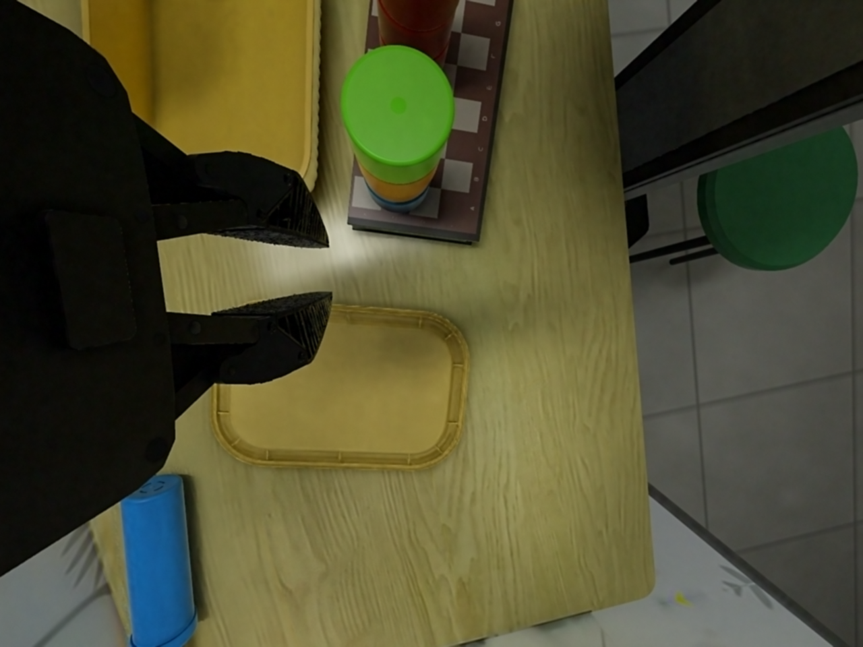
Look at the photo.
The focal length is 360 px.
- Is the surface at (610,322) left or right of the robot hand?
- Right
- Forward distance along the gripper's axis, fingertips to the surface at (610,322)?
- Roughly 0.225 meters
- how far in front of the tool tip is the surface at (388,273), along the approach
- Roughly 0.165 meters
- How far are the tips of the gripper jaws from the surface at (360,218)?
- Roughly 0.133 meters
- In the wrist cam view, is the surface at (610,322) up or down from where the gripper points, and by how much?
- 0.060 meters down
